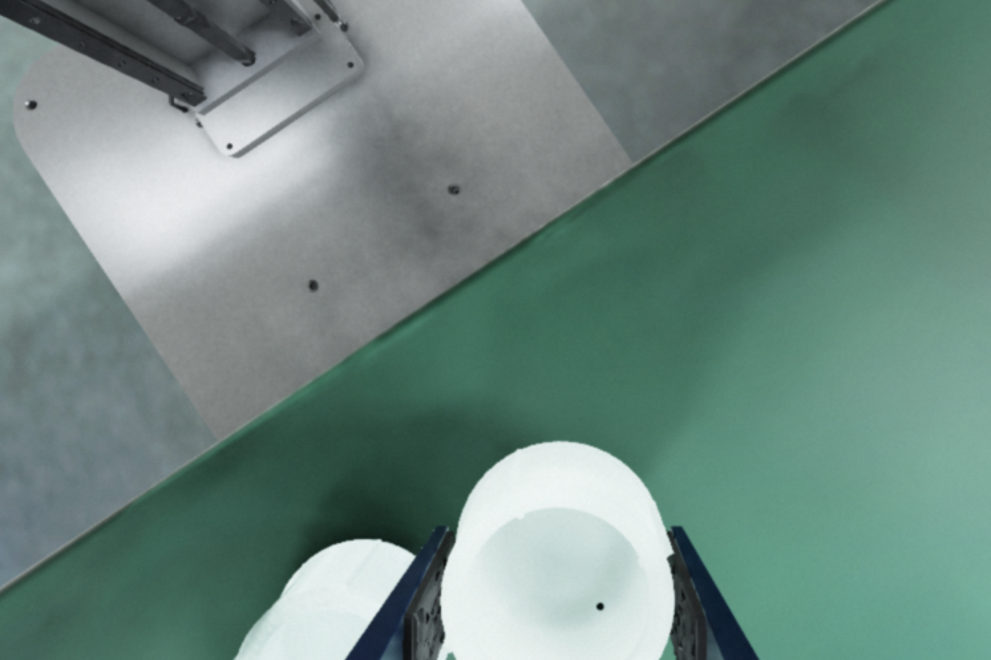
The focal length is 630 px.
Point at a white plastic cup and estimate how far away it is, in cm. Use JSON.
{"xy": [565, 594], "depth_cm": 20.2}
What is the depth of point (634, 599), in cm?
20.2
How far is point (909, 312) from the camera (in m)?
0.252
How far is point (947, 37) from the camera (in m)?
0.255
